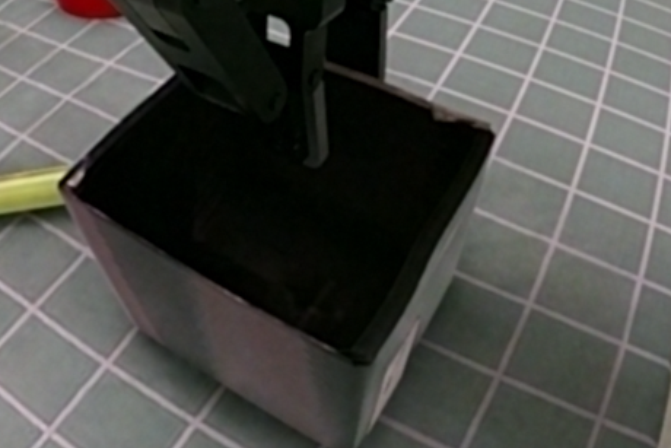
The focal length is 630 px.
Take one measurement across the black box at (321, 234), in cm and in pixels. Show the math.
Physical span ≈ 12.5 cm
Opposite edges: (121, 121), (439, 302)
Span in the image = √((439 − 121)² + (302 − 121)²) = 366 px
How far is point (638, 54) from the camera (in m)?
0.382
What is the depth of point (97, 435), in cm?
22.6
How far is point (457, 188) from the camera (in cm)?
18.0
